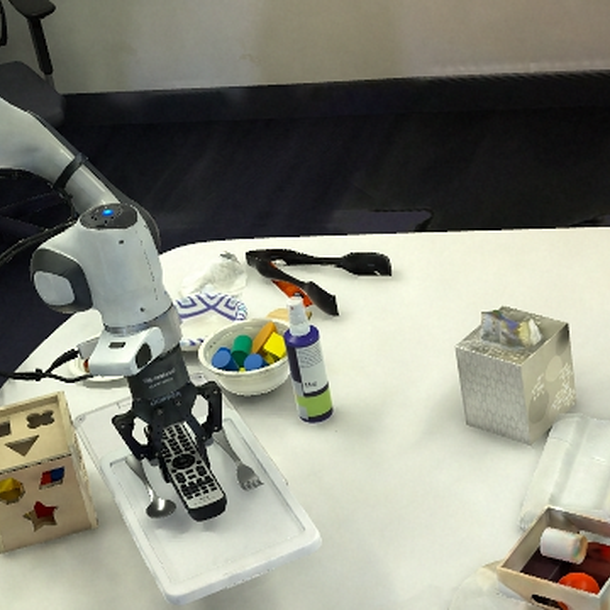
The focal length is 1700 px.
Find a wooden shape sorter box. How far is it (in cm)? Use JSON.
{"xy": [38, 434], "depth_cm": 230.1}
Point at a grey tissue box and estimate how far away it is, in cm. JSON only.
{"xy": [515, 354], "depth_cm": 223.7}
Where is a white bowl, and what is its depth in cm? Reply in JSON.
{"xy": [239, 382], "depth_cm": 248.7}
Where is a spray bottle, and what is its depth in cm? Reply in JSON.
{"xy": [305, 338], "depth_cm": 235.9}
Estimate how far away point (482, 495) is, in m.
2.210
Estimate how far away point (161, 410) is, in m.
2.082
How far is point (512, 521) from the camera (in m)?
2.155
